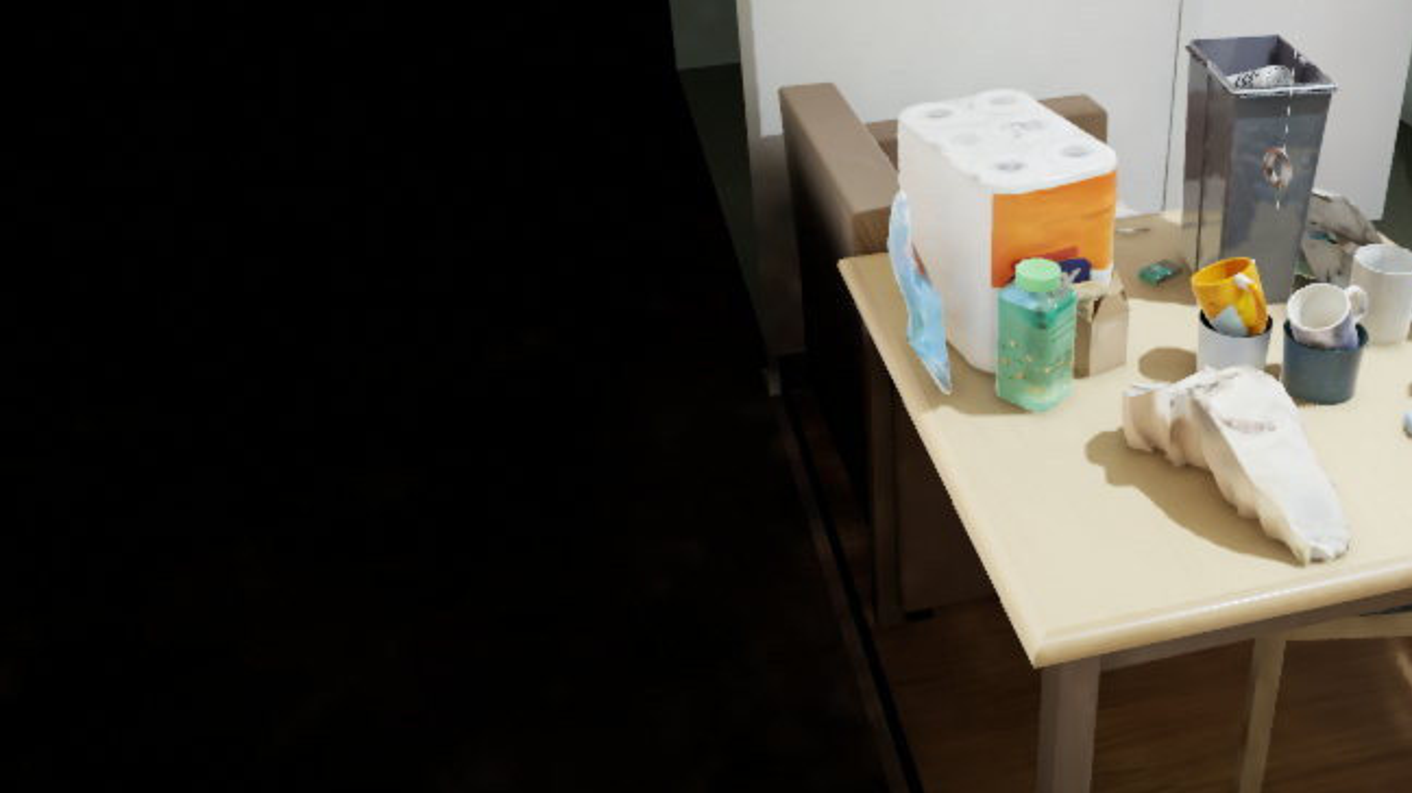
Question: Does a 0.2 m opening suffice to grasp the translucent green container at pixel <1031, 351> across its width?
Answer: yes

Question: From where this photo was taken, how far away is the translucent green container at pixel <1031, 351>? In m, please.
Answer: Seen from the camera, the translucent green container at pixel <1031, 351> lies at a depth of 1.61 m.

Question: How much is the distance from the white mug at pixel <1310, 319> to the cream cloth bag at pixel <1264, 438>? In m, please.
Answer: Straight-line distance, the white mug at pixel <1310, 319> to the cream cloth bag at pixel <1264, 438>: 0.33 m.

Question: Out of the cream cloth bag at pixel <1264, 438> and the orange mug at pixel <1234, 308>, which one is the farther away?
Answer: Between the cream cloth bag at pixel <1264, 438> and the orange mug at pixel <1234, 308>, the object deeper in the scene is the orange mug.

